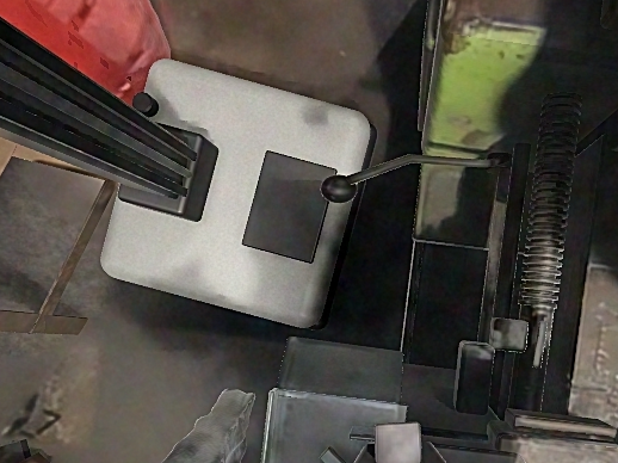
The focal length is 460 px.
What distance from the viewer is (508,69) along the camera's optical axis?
0.43 m

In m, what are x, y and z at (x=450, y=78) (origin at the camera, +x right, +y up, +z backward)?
(0.153, 0.148, -0.468)

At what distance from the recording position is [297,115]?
1.01 metres

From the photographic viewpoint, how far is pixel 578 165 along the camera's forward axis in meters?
0.53

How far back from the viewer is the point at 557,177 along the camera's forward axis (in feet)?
1.40

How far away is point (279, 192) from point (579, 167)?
0.60m

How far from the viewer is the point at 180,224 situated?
1.03 meters

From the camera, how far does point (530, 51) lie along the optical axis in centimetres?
39.4

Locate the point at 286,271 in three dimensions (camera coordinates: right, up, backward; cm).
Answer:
(-2.0, -9.5, -97.3)

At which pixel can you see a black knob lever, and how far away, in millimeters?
(340, 187), 524 millimeters

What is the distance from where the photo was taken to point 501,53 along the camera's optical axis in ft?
1.33

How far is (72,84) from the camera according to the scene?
0.64 meters
